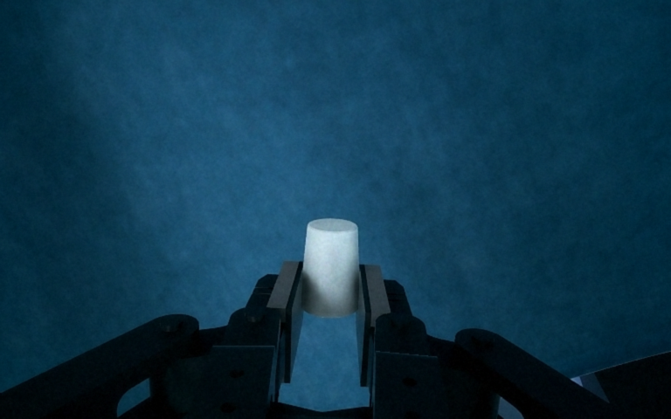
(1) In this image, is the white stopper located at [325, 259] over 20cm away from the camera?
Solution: No
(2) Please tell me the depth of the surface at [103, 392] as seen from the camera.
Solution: 8.7cm
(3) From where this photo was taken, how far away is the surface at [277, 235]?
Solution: 26.1cm
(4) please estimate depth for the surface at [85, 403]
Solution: 8.4cm
